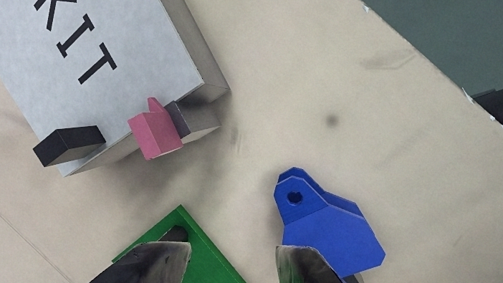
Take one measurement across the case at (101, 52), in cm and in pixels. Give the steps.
True size ≈ 13.2 cm
Endpoints: (13, 98), (188, 7)
Size in pixels = √((188 − 13)² + (98 − 7)²) = 197 px
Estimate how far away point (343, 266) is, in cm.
14.4
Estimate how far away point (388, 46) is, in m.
0.13
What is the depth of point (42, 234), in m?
0.26
